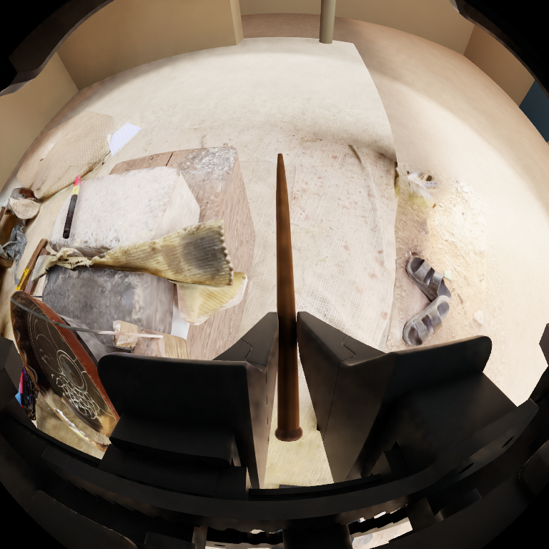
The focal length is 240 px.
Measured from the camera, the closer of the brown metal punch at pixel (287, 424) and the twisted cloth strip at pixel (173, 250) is the brown metal punch.
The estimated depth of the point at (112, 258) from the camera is 7.0 in.
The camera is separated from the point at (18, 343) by 6.2 in.
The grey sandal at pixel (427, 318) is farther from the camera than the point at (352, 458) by 30.8 in.
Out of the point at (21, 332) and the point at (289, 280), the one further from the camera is the point at (21, 332).
